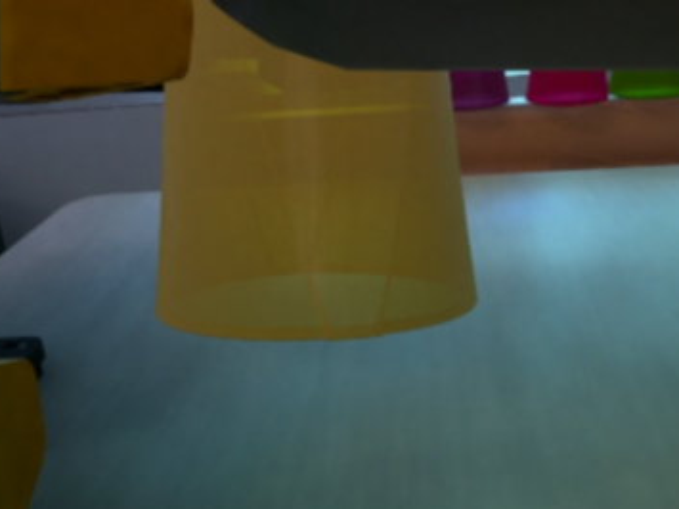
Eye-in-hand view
Query: Q: in the gripper's frame, how should the end effector translate to align with the surface at (x=12, y=77), in centimetres?
Result: Correction is 7.3 cm to the left and 3.2 cm up.
Query: Q: in the gripper's frame, how should the end effector translate to align with the surface at (x=14, y=73), in centimetres?
Result: Correction is 7.2 cm to the left and 3.3 cm up.
Query: How far does the arm still need to advance before the fingertips are even with the surface at (x=14, y=73), in centimetres?
Result: 6.5 cm from the fingertips.
Query: How far in front of the tool tip does the surface at (x=12, y=77) sit along the gripper's pointing direction, ignoring sideways offset, in centimetres?
Result: 6.5 cm in the pointing direction.
